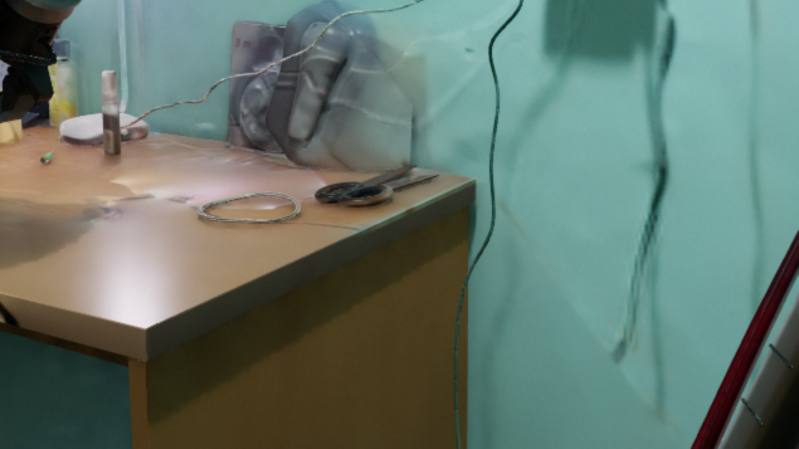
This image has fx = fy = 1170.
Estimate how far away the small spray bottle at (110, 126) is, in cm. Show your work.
Physical size: about 7.1 cm
Edge pixels: (110, 100), (112, 154)
Size in the image = sqrt((112 - 110)^2 + (154 - 100)^2) = 54 px
Depth = focal length * physical size / size in the image = 1170 * 7.1 / 54 = 153.8 cm
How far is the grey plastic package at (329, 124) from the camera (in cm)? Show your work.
Physical size: about 16.0 cm
Edge pixels: (287, 158), (391, 78)
Size in the image = sqrt((391 - 287)^2 + (158 - 78)^2) = 131 px
Depth = focal length * physical size / size in the image = 1170 * 16.0 / 131 = 142.9 cm
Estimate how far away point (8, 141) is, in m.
1.584
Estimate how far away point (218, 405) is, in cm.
102.2
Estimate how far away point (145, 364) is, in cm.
94.1
